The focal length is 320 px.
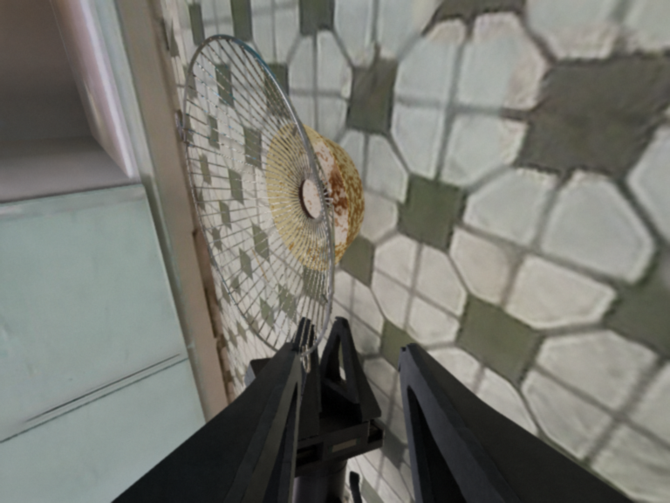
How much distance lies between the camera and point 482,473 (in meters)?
0.050

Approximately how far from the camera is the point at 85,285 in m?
0.519

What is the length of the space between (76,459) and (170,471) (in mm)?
827

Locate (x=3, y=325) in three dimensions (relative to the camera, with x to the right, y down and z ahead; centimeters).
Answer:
(-48.6, 10.8, 47.2)

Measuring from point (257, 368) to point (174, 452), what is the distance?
0.913 ft

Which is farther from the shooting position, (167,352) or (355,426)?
(167,352)

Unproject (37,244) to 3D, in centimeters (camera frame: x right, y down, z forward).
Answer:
(-42.7, -1.1, 46.1)

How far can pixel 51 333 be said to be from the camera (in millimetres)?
514

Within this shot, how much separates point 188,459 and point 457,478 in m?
0.047

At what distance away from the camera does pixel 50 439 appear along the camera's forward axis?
575mm

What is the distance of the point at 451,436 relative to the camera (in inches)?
2.40

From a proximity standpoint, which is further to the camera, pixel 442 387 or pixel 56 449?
pixel 56 449

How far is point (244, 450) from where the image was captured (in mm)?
55

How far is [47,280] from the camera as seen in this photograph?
48.5cm

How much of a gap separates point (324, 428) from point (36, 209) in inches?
19.47

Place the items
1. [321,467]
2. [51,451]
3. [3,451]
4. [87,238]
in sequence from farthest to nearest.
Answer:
[51,451] → [3,451] → [87,238] → [321,467]

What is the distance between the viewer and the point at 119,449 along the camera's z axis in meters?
0.670
